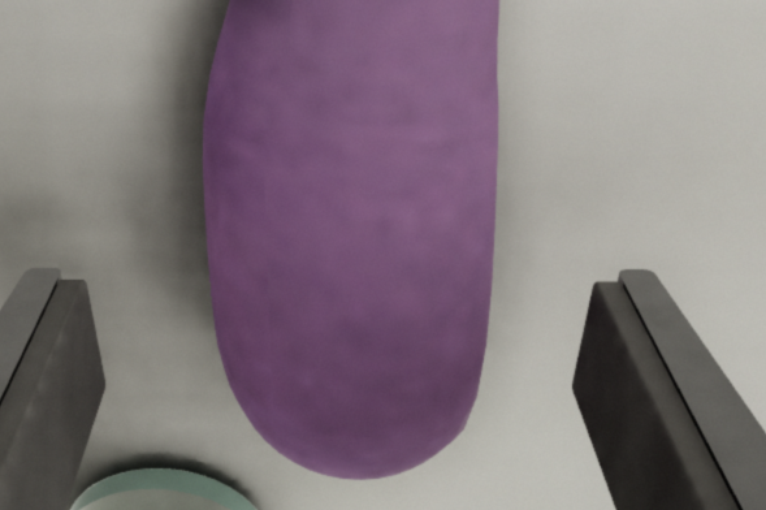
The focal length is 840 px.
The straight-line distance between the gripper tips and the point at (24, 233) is 2.4 inches.
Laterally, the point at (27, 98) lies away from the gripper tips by 1.8 inches left.
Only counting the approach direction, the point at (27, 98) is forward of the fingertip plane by 1.3 inches.
